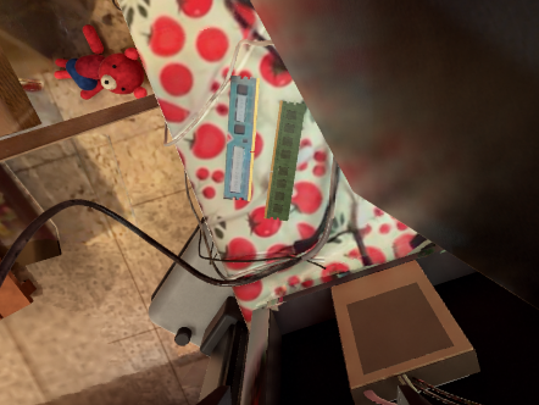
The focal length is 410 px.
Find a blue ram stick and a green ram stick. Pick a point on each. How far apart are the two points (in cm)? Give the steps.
Blue ram stick: pixel (242, 154), depth ≈ 43.0 cm
Green ram stick: pixel (281, 184), depth ≈ 44.0 cm
Difference across the image ≈ 5.2 cm
Depth difference = 44.0 − 43.0 = 1.0 cm
Straight-line distance = √(difference across the image² + depth difference²) = √(5.2² + 1.0²) = 5.3 cm
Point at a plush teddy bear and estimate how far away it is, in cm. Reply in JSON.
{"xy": [117, 68], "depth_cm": 102.2}
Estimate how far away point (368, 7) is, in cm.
10.0
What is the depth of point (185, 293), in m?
1.067
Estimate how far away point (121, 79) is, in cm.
102.9
